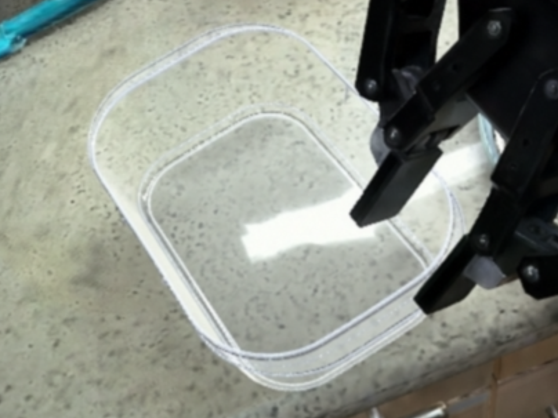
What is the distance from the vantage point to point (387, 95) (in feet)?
0.997

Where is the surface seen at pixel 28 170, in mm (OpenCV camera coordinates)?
(-151, -23, 514)

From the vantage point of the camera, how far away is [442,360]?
16.38 inches

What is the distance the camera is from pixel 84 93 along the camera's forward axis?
0.541 meters

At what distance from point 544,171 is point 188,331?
0.224m

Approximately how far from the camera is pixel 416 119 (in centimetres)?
29.0

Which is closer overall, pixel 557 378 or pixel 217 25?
pixel 217 25

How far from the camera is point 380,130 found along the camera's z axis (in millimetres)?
312

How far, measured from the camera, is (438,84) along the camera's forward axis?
277 mm

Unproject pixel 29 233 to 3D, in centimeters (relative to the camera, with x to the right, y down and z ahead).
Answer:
(-14.2, 1.4, 48.8)

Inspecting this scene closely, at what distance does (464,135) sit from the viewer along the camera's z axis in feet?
1.567

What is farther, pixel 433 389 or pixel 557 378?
pixel 557 378

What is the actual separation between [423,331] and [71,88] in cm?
27.3

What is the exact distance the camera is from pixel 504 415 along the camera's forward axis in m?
0.629

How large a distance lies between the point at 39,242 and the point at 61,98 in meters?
0.106

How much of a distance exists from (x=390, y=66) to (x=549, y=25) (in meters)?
0.063

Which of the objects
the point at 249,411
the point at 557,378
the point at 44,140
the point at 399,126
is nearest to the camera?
the point at 399,126

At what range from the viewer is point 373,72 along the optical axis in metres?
0.301

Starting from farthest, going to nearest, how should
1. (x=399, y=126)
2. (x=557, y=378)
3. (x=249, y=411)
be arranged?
(x=557, y=378)
(x=249, y=411)
(x=399, y=126)

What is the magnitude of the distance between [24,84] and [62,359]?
0.202 meters

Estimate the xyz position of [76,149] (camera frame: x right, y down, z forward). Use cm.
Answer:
(-12.2, -3.6, 51.7)

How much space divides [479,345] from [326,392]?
75mm
